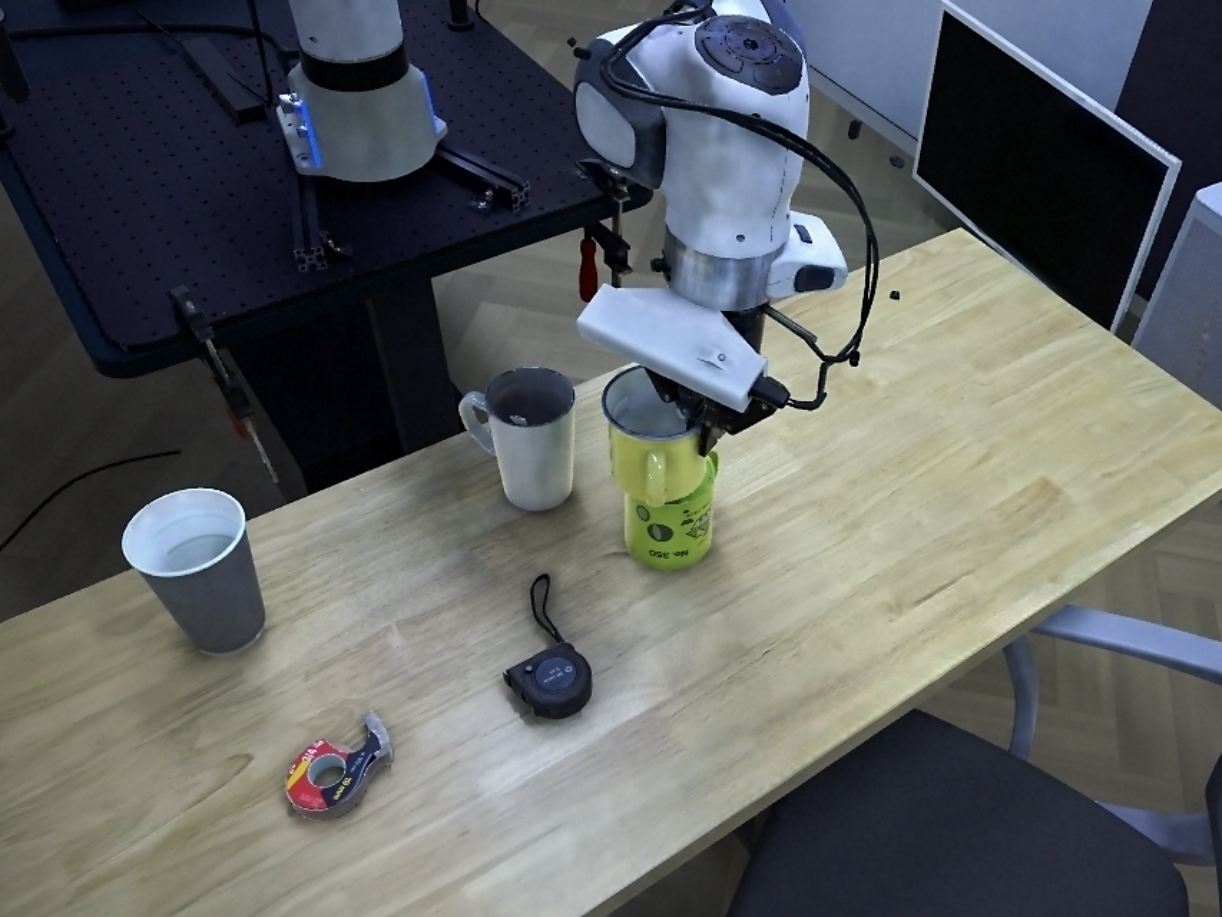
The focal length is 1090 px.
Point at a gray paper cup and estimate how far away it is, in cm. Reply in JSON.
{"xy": [185, 533], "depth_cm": 92.8}
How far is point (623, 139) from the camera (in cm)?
71.4
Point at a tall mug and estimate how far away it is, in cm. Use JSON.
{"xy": [545, 444], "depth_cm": 101.7}
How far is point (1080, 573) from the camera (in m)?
1.082
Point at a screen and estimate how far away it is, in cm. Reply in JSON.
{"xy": [989, 158], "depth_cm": 239.3}
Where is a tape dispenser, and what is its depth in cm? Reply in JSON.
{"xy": [344, 790], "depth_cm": 85.5}
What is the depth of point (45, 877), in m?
0.812
